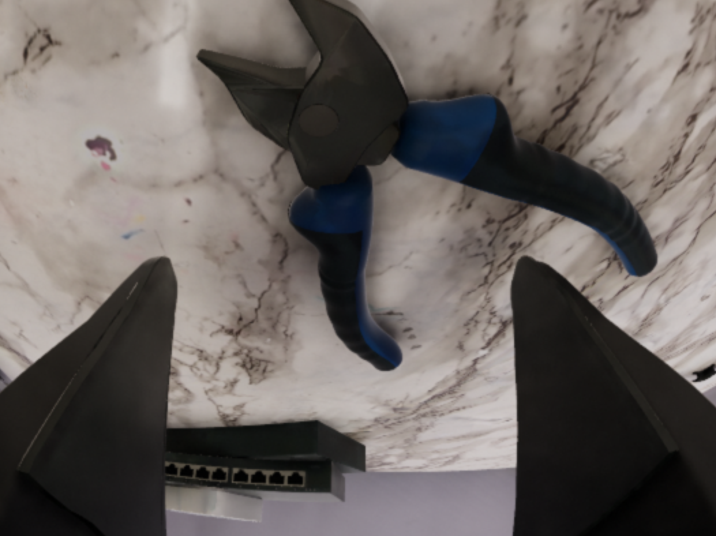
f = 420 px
(1) Could you estimate how far the spot at (x=30, y=498) is from the camera, in metres?
Solution: 0.038 m
(2) Camera-to-dark grey network switch seen at (x=255, y=473) range, in metres?
Solution: 0.281 m
(3) Range to the small network switch seen at (x=194, y=495), in metres?
Solution: 0.271 m
(4) Distance of the dark grey network switch seen at (x=255, y=473) relative to the small network switch seen at (x=194, y=495), in metres?
Solution: 0.055 m
(5) Can you measure the pliers seen at (x=358, y=96) to the spot at (x=558, y=216), in metres?
Solution: 0.081 m
(6) Could you work out the distance between the spot at (x=117, y=228) and the spot at (x=433, y=49), in metres?
Solution: 0.109 m
